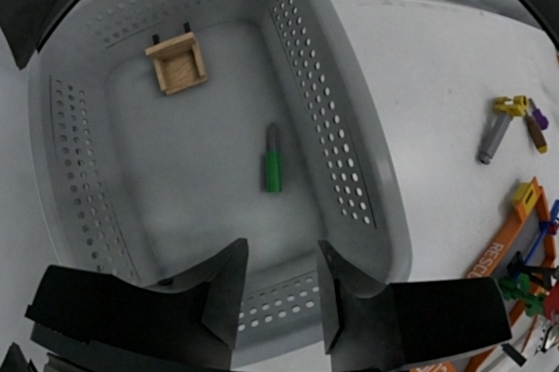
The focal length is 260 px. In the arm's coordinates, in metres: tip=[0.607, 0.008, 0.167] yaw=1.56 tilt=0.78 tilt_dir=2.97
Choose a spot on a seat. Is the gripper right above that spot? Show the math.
Seat: pixel (173, 64)
Spot straight below the gripper: (269, 214)
Error right in the picture ≈ -0.104 m
Error up in the picture ≈ 0.159 m
Picture right, in the arm's axes = (cos(yaw), sin(yaw)) = (cos(1.56), sin(1.56)) = (0.011, 1.000)
Picture up, in the arm's axes = (-sin(yaw), cos(yaw)) = (-1.000, 0.011)
Move = error right × picture right + error up × picture up = -0.104 × (0.011, 1.000) + 0.159 × (-1.000, 0.011) = (-0.160, -0.102) m
New position = tip + move = (0.607, 0.008) + (-0.160, -0.102) = (0.447, -0.094) m
Length of the move = √((-0.160)² + (-0.102)²) = 0.190 m
Lined up (within 0.02 m)? 0.190 ≥ 0.02, so no
